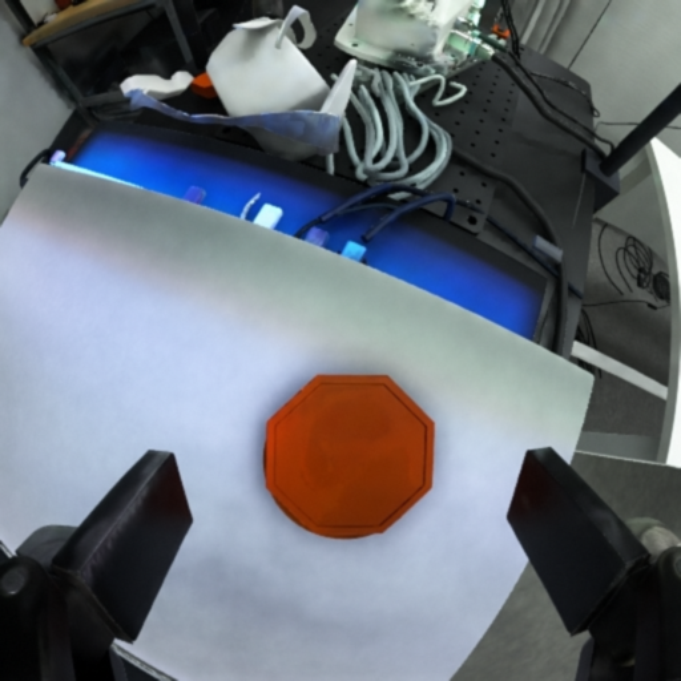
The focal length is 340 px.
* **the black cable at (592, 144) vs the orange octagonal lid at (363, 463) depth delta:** 18 cm
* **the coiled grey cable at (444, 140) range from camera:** 28 cm
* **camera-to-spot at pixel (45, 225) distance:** 15 cm
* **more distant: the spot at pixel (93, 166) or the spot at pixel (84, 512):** the spot at pixel (93, 166)
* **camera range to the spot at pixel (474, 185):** 30 cm
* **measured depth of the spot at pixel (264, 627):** 11 cm
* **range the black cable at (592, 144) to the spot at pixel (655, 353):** 149 cm
